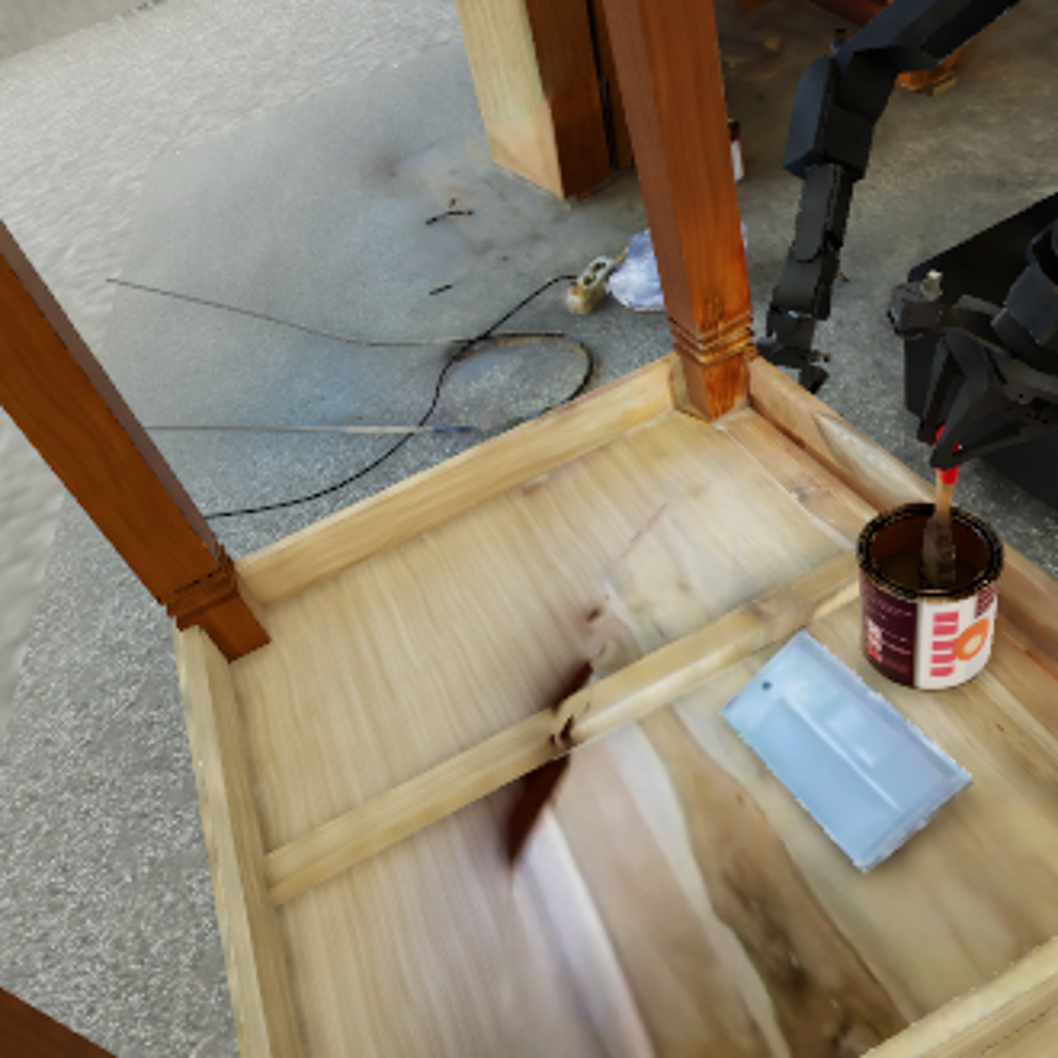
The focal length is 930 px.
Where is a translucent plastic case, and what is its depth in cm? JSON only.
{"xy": [796, 719], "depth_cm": 77.8}
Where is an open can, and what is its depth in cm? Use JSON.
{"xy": [931, 649], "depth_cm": 75.3}
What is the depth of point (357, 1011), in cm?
72.1
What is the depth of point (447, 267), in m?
2.41
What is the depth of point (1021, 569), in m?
0.77
